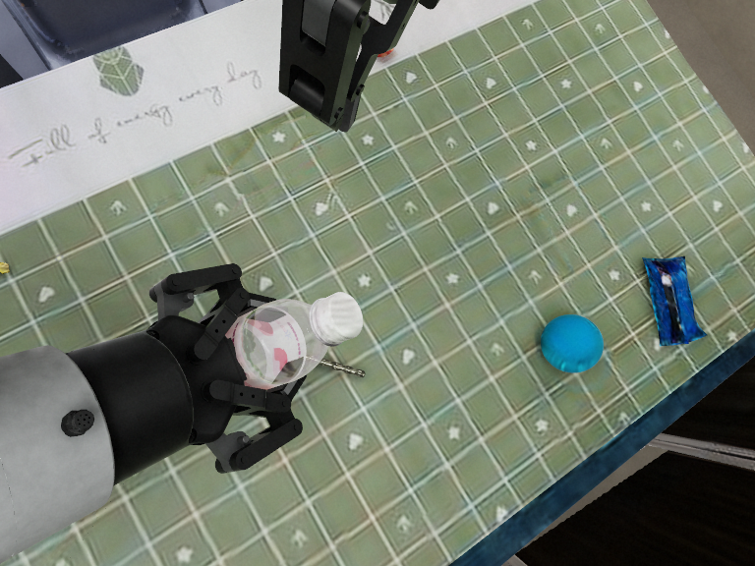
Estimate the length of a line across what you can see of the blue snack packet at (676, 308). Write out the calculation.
Physical size ≈ 10.9 cm
Endpoints: (666, 258), (683, 343)
Size in pixels = √((683 − 666)² + (343 − 258)²) = 87 px
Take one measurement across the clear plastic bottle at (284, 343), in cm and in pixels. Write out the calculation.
Physical size ≈ 5.6 cm
Endpoints: (269, 302), (298, 378)
Size in pixels = √((298 − 269)² + (378 − 302)²) = 81 px
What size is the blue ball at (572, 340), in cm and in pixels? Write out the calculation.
Physical size ≈ 6.5 cm
Endpoints: (572, 314), (572, 373)
Size in pixels = 373 − 314 = 59 px
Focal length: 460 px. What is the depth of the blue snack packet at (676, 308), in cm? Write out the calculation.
Distance = focal length × physical size / size in pixels = 460 × 10.9 / 87 = 57.6 cm
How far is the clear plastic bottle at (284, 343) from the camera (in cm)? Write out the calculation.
Distance = focal length × physical size / size in pixels = 460 × 5.6 / 81 = 31.8 cm
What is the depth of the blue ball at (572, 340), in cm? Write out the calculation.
Distance = focal length × physical size / size in pixels = 460 × 6.5 / 59 = 50.7 cm
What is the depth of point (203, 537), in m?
0.448
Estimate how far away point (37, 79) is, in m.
0.505
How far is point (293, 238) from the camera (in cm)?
52.0
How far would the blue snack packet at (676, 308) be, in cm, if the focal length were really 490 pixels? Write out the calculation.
Distance = focal length × physical size / size in pixels = 490 × 10.9 / 87 = 61.4 cm
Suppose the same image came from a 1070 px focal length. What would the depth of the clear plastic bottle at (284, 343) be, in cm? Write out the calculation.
Distance = focal length × physical size / size in pixels = 1070 × 5.6 / 81 = 74.0 cm
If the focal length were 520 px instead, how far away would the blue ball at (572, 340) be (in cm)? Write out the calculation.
Distance = focal length × physical size / size in pixels = 520 × 6.5 / 59 = 57.3 cm
